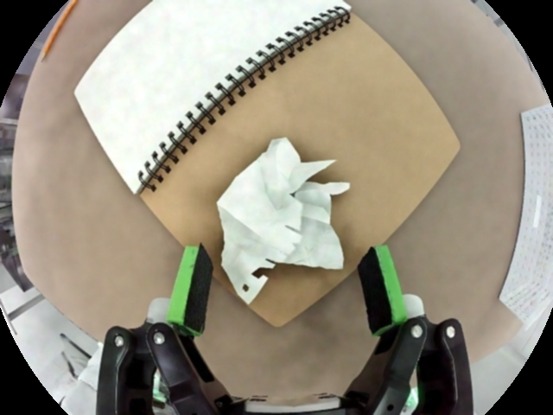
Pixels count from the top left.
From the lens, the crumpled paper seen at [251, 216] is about 3.3 inches away.
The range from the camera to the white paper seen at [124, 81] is 3.9 inches.
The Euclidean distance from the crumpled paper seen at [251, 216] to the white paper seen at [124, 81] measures 5.6 inches.
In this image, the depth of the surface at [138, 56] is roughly 3.8 inches.
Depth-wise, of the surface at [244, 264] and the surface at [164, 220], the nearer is the surface at [244, 264].
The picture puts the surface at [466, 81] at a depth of 4.1 inches.
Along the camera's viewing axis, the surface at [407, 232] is 4.9 inches out.
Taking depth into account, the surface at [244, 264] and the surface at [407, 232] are 4.5 inches apart.
